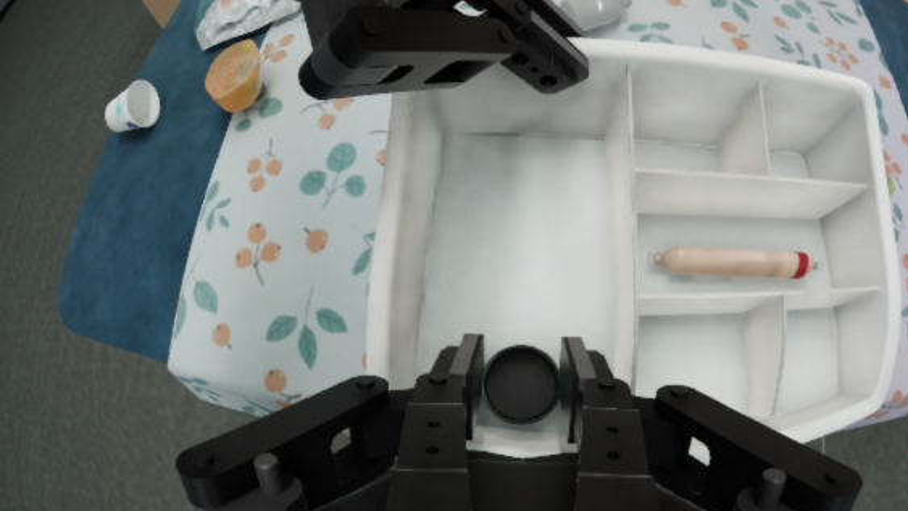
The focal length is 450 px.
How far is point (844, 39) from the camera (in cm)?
52.5
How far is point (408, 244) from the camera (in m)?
0.165
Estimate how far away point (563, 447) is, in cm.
14.6
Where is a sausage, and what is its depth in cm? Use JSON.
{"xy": [803, 266], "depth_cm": 17.4}
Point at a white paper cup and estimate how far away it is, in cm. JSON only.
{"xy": [129, 105], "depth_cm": 45.6}
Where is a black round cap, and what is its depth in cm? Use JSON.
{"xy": [523, 381], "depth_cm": 15.7}
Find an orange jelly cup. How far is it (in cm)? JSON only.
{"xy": [239, 58], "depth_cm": 42.4}
